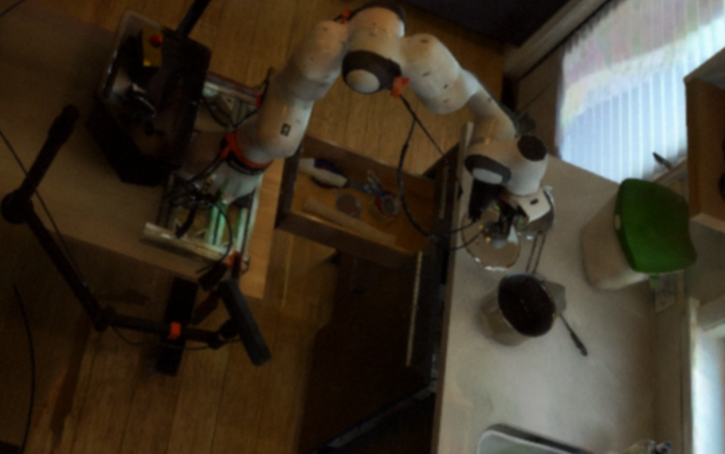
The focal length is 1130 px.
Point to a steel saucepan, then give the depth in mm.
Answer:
[525, 313], 2918 mm

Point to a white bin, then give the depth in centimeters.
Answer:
[637,214], 294.8 centimeters

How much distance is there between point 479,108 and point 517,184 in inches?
7.50

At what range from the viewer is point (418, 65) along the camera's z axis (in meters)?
2.296

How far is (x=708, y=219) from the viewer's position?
8.584 ft

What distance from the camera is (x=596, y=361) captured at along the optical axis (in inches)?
117.10

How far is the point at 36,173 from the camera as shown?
7.124ft

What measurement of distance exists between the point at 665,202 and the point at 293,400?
1.305 metres

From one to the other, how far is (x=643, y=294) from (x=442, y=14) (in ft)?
5.521

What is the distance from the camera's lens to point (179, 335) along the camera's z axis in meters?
2.128

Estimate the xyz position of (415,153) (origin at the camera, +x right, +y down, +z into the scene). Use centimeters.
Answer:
(19.7, -27.2, 420.7)

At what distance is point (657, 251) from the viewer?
2.920 meters

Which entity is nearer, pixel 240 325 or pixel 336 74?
pixel 240 325

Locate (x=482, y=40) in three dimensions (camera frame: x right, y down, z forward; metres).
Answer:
(0.489, -0.758, 4.621)

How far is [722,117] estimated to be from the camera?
2772mm

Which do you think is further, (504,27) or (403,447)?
(504,27)

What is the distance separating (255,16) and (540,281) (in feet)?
5.811

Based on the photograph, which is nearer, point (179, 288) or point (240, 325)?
point (240, 325)

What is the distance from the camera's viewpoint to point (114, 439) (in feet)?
10.607
